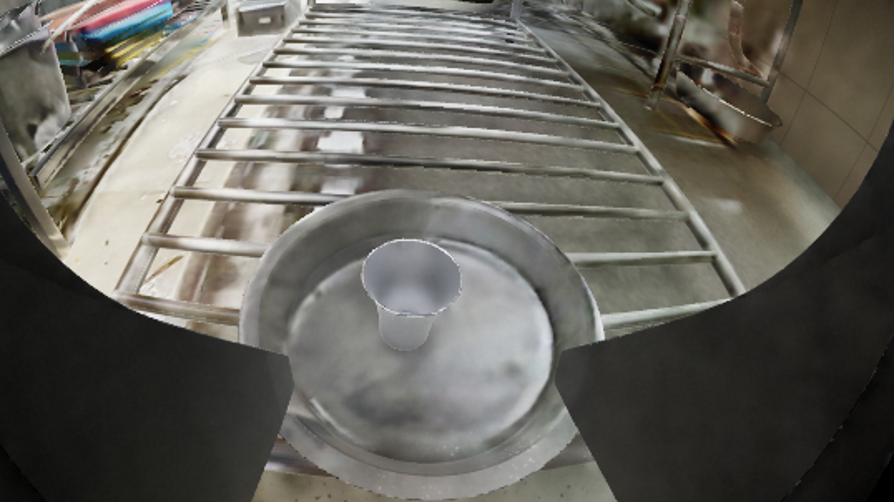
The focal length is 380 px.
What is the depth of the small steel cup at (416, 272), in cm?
25.6
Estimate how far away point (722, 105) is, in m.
0.798
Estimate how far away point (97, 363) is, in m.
0.029
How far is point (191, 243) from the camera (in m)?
0.333
